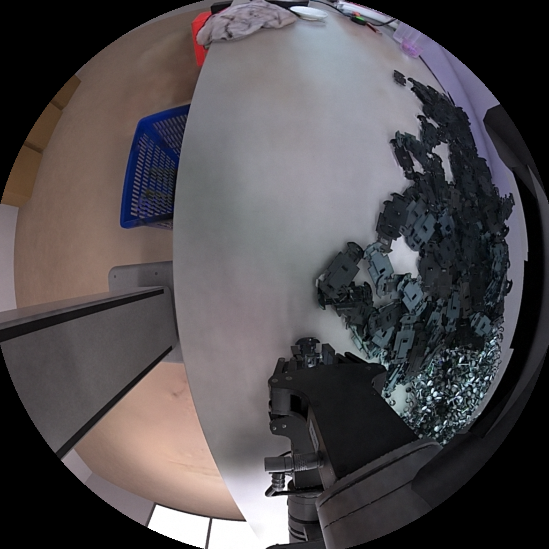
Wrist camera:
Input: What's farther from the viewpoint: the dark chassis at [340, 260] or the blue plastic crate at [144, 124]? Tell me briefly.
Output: The blue plastic crate, it's more distant.
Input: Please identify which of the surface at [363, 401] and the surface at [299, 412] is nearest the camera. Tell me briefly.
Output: The surface at [363, 401] is nearer the lens.
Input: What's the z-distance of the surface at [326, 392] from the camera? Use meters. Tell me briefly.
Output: That's 0.100 metres.
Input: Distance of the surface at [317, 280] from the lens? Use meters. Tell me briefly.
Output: That's 0.195 metres.
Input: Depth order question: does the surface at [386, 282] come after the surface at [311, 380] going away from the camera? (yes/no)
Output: Yes
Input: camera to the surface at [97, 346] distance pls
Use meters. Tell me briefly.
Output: 0.246 metres.
